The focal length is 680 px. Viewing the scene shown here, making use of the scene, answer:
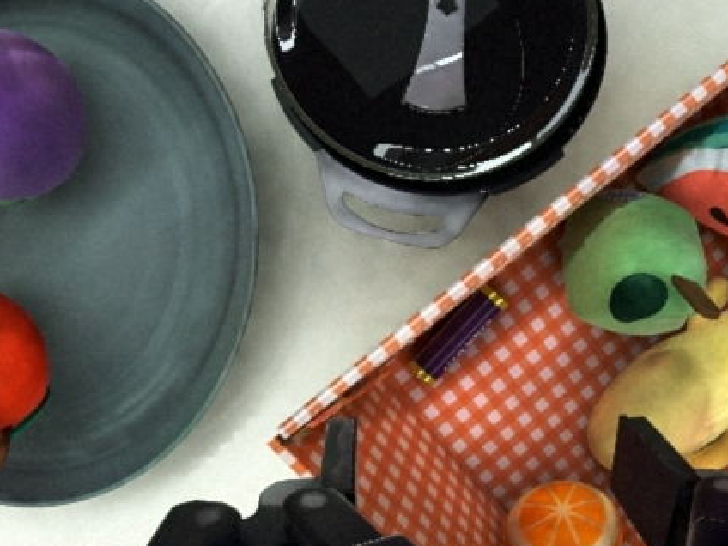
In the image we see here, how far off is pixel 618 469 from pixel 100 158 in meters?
0.25

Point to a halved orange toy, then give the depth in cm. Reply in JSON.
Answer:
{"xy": [581, 533], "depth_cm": 26.2}

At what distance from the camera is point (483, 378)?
30.4 centimetres

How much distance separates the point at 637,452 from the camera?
14.5cm

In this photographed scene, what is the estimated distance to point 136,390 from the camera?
0.30 metres

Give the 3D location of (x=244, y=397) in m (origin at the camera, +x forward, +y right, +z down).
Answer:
(0.312, -0.057, 0.058)

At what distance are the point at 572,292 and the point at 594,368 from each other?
2.27 inches

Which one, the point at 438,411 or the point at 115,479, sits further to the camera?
the point at 438,411

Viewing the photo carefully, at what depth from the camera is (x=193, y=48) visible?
0.25 metres

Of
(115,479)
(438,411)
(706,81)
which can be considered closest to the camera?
(706,81)

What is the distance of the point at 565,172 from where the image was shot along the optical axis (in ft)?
0.99

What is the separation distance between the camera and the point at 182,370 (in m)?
0.30

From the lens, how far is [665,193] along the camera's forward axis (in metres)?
0.27

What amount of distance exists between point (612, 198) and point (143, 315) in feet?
0.68

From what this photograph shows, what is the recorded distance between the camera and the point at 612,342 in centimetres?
30.3

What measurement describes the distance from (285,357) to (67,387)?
0.11m

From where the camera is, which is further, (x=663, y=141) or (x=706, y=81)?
(x=663, y=141)

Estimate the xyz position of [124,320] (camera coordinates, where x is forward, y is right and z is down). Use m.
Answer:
(0.297, -0.110, 0.020)

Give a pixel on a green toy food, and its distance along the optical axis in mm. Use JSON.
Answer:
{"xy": [644, 275], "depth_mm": 221}

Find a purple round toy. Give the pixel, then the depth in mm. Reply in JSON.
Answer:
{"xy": [0, 90], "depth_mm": 212}
